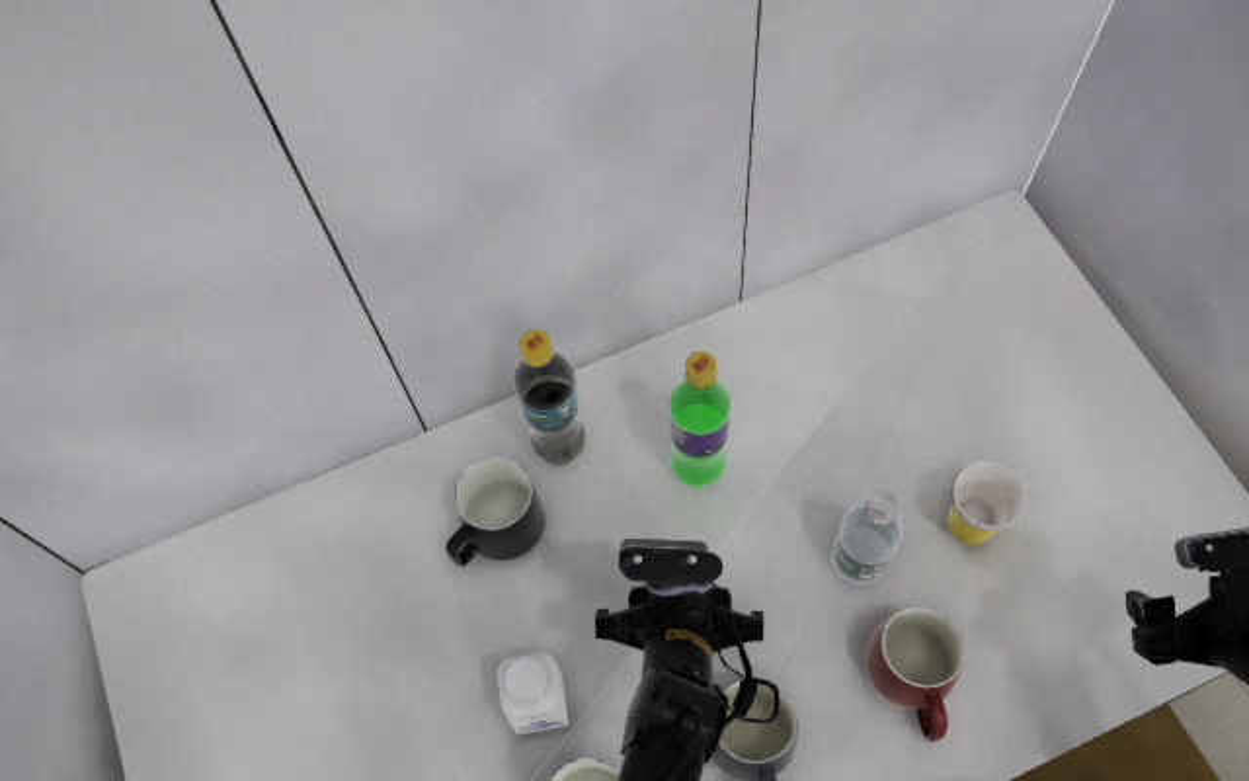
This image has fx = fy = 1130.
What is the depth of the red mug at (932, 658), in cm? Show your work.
Physical size ≈ 9.8 cm
Edges: (890, 702), (959, 632)
Apparent size = sqrt((959 - 890)^2 + (702 - 632)^2) = 98 px
Depth = focal length * physical size / apparent size = 1130 * 9.8 / 98 = 113.0 cm
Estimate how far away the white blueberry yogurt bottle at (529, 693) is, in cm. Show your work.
Physical size ≈ 6.1 cm
Edges: (500, 698), (563, 688)
Apparent size = sqrt((563 - 500)^2 + (698 - 688)^2) = 64 px
Depth = focal length * physical size / apparent size = 1130 * 6.1 / 64 = 107.7 cm
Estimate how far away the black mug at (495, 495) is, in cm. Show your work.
Physical size ≈ 11.2 cm
Edges: (495, 456), (495, 560)
Apparent size = 560 - 456 = 104 px
Depth = focal length * physical size / apparent size = 1130 * 11.2 / 104 = 121.7 cm
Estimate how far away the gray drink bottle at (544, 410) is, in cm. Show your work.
Physical size ≈ 6.0 cm
Edges: (523, 417), (579, 401)
Apparent size = sqrt((579 - 523)^2 + (417 - 401)^2) = 58 px
Depth = focal length * physical size / apparent size = 1130 * 6.0 / 58 = 116.9 cm
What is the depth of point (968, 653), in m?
1.168
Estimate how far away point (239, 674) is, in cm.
119.4
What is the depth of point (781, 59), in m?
1.024
